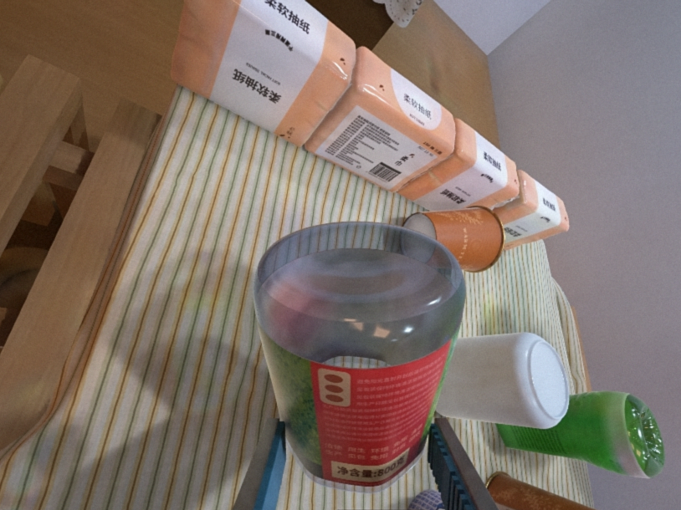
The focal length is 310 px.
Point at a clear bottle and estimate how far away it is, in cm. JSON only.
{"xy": [363, 416], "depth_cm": 11.1}
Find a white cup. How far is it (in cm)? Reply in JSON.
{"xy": [474, 386], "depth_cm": 25.3}
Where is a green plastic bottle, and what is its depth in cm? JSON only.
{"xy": [633, 449], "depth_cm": 24.9}
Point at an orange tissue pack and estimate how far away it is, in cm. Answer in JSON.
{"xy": [253, 53], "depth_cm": 20.9}
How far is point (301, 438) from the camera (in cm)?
13.3
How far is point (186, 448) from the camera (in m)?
0.180
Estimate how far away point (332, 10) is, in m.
0.809
